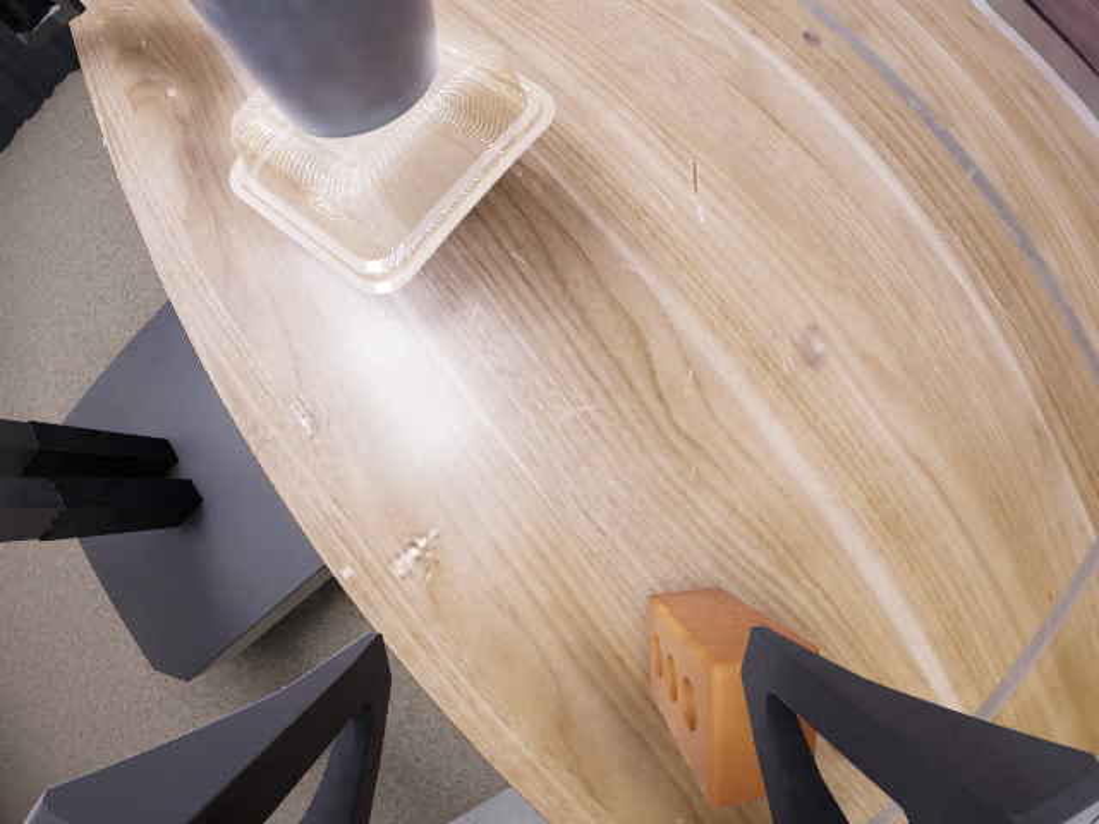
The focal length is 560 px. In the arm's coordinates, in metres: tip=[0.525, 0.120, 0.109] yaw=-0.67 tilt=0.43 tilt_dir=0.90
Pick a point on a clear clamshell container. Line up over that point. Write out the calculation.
Clear clamshell container: pixel (358, 194)
Where the gripper would land: (554, 554)
Gap right in the image ≈ -0.073 m
Gap up in the image ≈ 0.141 m
Image right, in the arm's axes = (cos(yaw), sin(yaw)) = (cos(-0.67), sin(-0.67)) = (0.784, -0.621)
Image up, in the arm's axes = (-sin(yaw), cos(yaw)) = (0.621, 0.784)
Move = gap right × image right + gap up × image up = -0.073 × (0.784, -0.621) + 0.141 × (0.621, 0.784) = (0.030, 0.156) m
Goal = tip + move = (0.525, 0.120) + (0.030, 0.156) = (0.555, 0.276) m
Length of the move = √(0.030² + 0.156²) = 0.159 m
Lined up already (within 0.02 m)? 0.159 ≥ 0.02, so no
